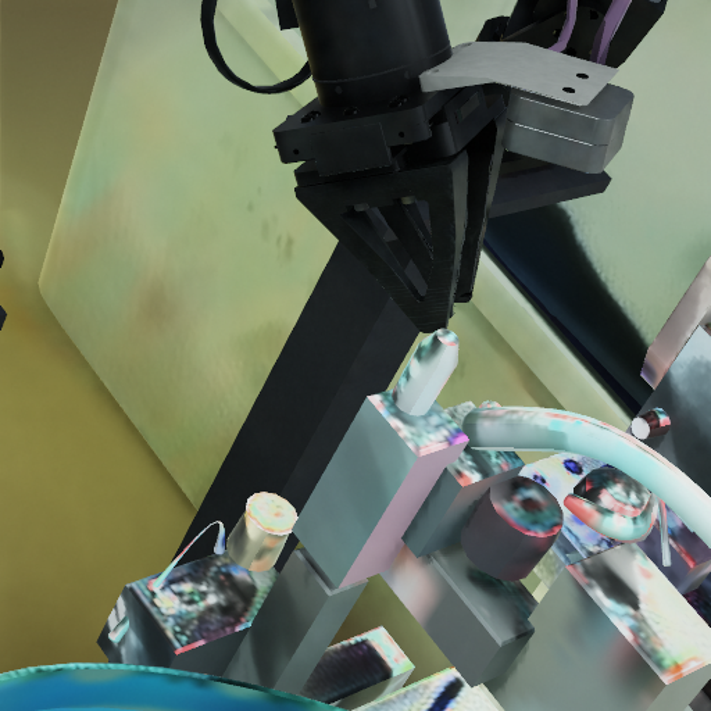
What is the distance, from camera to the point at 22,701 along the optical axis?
1.966ft

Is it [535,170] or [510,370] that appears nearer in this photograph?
[535,170]

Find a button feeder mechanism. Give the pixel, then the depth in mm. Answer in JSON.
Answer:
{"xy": [438, 482], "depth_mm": 633}

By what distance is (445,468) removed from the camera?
24.80 inches

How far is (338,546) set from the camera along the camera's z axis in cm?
64.5

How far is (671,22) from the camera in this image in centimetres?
226.5

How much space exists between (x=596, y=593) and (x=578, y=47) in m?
0.610

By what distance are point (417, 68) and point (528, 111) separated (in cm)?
5.1

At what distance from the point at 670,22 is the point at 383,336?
1025 mm

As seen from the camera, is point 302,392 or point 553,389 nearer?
point 302,392

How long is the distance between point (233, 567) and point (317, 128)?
186mm

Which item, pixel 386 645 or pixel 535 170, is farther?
pixel 535 170

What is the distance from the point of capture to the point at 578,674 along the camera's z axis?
64.0 centimetres

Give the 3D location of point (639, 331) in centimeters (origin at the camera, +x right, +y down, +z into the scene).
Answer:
(33.0, -2.8, 237.9)

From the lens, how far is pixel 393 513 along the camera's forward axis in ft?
2.071

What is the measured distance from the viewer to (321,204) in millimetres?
818

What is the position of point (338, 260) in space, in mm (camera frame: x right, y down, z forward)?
(-11, -63, 1353)

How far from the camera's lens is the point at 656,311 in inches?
92.87
